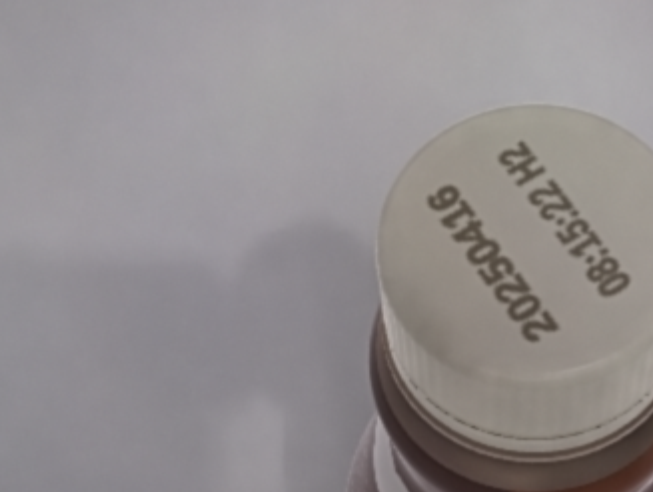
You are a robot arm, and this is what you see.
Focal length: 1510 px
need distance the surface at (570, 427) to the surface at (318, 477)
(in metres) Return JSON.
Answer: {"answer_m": 0.17}
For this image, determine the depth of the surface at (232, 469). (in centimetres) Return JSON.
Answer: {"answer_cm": 31}
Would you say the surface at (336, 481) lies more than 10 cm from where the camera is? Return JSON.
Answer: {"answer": true}
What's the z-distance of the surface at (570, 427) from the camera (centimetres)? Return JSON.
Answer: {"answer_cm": 15}
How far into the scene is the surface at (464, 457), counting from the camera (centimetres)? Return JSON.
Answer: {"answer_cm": 16}
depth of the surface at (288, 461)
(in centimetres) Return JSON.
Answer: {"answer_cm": 31}
